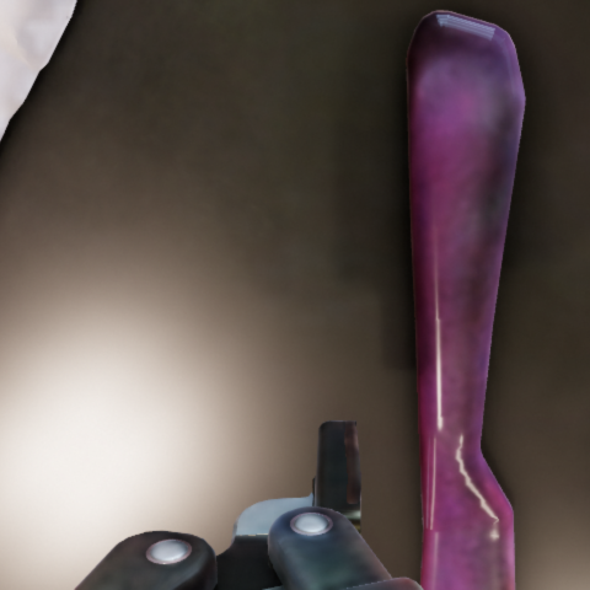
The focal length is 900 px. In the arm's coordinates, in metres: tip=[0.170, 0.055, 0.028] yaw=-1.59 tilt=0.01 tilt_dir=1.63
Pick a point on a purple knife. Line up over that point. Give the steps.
Purple knife: pixel (468, 54)
Spot straight below the gripper: (468, 411)
Gap right in the picture: about -0.002 m
Gap up in the picture: about 0.073 m
Picture right, in the arm's axes = (cos(yaw), sin(yaw)) = (cos(-1.59), sin(-1.59)) = (-0.019, -1.000)
Picture up, in the arm's axes = (-sin(yaw), cos(yaw)) = (1.000, -0.019)
Move = gap right * picture right + gap up * picture up = -0.002 * (-0.019, -1.000) + 0.073 * (1.000, -0.019) = (0.073, 0.001) m
New position = tip + move = (0.170, 0.055) + (0.073, 0.001) = (0.243, 0.056) m
Distance to move = sqrt(0.073^2 + 0.001^2) = 0.073 m
Lined up before the move (within 0.02 m)? 0.073 >= 0.02, so no
